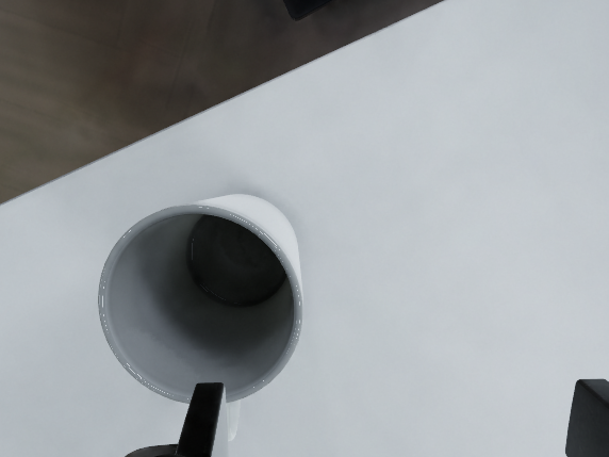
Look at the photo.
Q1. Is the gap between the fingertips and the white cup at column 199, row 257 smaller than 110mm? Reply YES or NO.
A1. NO

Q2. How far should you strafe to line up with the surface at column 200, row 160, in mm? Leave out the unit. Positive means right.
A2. -75

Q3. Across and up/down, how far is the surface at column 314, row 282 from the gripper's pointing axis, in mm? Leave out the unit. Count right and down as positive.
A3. -7, 28

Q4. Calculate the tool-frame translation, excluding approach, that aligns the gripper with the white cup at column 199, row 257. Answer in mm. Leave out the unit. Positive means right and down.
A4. -75, 11

